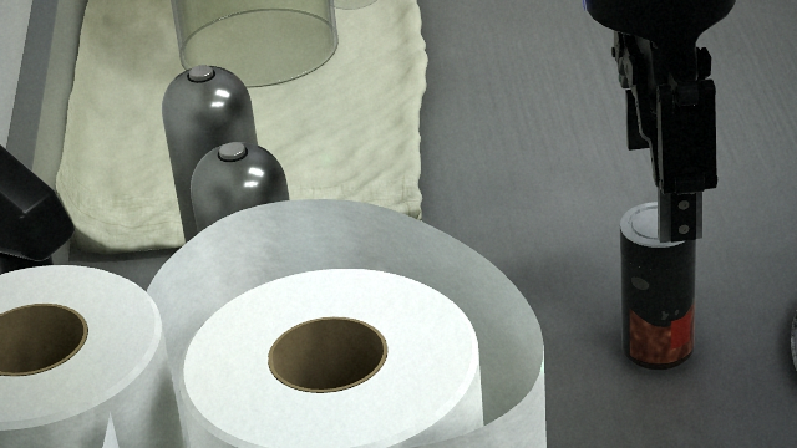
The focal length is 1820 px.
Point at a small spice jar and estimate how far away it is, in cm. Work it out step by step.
Pixel: (644, 324)
Endpoints: (621, 310), (694, 310)
Apparent size = 694 - 621 = 73 px
True size ≈ 4.0 cm
Depth = focal length · true size / apparent size = 1820 · 4.0 / 73 = 99.7 cm
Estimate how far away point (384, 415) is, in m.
0.588
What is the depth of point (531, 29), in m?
1.360
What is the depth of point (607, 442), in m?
0.976
